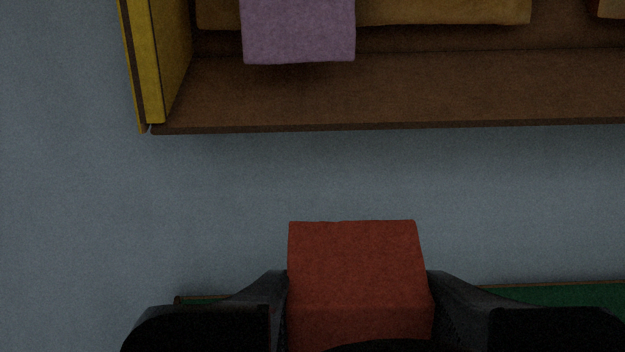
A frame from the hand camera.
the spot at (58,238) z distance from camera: 30.0 cm
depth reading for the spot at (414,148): 27.9 cm
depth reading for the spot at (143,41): 19.2 cm
